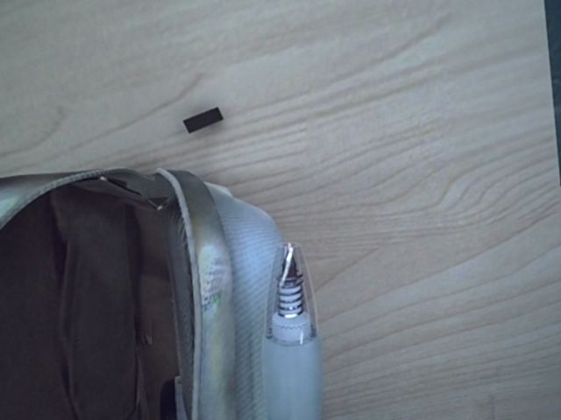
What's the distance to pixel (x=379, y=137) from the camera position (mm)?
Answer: 195
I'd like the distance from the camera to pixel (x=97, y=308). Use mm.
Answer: 172
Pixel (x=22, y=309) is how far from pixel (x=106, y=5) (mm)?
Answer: 129
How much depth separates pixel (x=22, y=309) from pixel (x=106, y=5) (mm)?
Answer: 46
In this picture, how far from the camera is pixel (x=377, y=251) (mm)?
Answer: 206
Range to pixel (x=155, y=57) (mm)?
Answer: 190
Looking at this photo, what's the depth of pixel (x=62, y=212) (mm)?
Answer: 149
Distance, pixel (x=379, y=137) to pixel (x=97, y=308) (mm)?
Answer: 140
